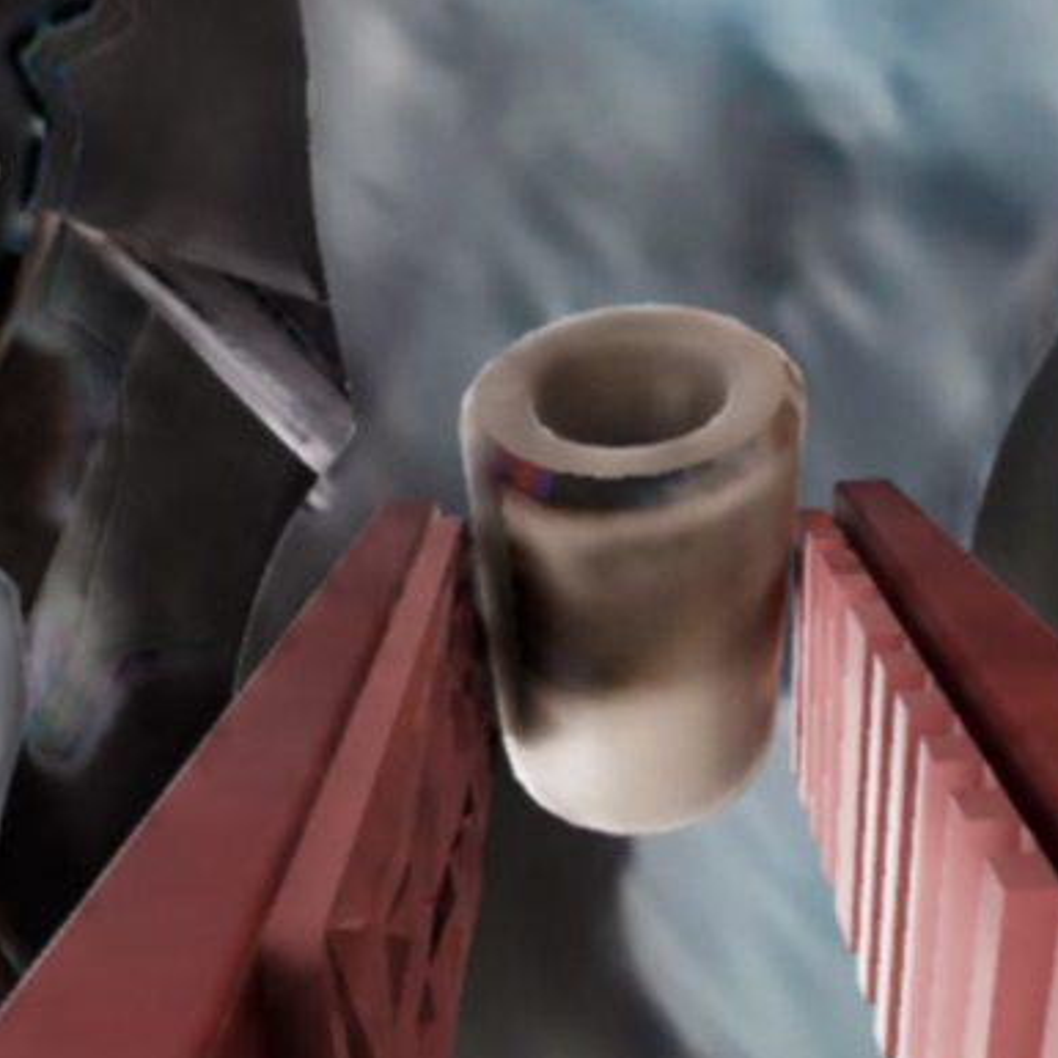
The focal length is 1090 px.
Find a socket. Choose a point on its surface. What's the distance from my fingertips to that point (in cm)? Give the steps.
Where the fingertips would meet: pixel (642, 642), depth ≈ 7.8 cm
Socket: pixel (674, 715), depth ≈ 7.4 cm
Forward = object depth − fingertip depth = 7.4 − 7.8 = -0.4 cm
Right of the fingertips ≈ 0.2 cm
Down from the fingertips ≈ 0.5 cm
Straight-line distance = √(forward² + right² + down²) = √((-0.4)² + 0.2² + 0.5²) = 0.7 cm
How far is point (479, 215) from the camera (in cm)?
16.5
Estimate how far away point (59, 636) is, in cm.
25.9
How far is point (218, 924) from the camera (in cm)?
3.4
